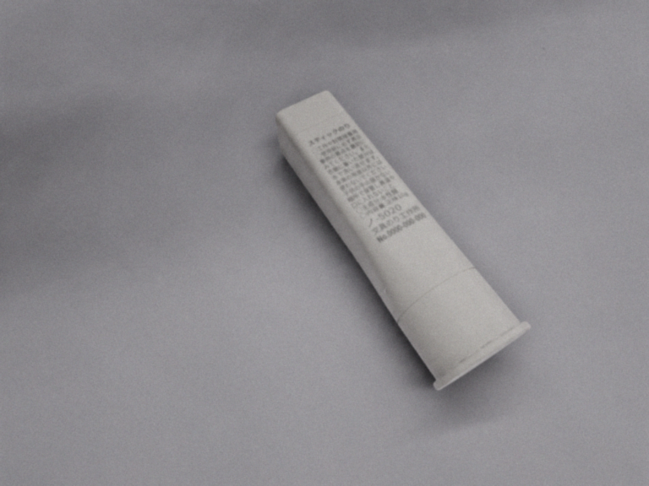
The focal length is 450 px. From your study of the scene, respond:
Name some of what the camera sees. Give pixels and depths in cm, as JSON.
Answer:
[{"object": "white glue stick", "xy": [379, 210], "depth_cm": 11.5}]

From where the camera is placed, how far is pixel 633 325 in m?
0.124

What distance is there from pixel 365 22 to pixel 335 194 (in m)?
0.094

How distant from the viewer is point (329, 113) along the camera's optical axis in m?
0.131

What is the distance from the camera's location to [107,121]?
155 mm

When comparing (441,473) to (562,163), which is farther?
(562,163)

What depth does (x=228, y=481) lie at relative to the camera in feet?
0.353

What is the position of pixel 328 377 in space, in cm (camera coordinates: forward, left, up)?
(11.8, -0.1, -3.6)

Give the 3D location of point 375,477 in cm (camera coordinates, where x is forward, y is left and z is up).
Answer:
(10.8, -1.2, -5.7)

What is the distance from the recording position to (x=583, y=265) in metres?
0.131

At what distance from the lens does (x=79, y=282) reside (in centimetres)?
13.0

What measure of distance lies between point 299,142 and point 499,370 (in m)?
0.083

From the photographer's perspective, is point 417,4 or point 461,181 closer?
point 461,181

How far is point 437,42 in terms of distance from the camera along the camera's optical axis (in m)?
0.171

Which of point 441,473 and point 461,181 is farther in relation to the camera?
point 461,181

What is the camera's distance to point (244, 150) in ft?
0.491

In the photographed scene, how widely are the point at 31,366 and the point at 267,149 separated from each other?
9.2cm
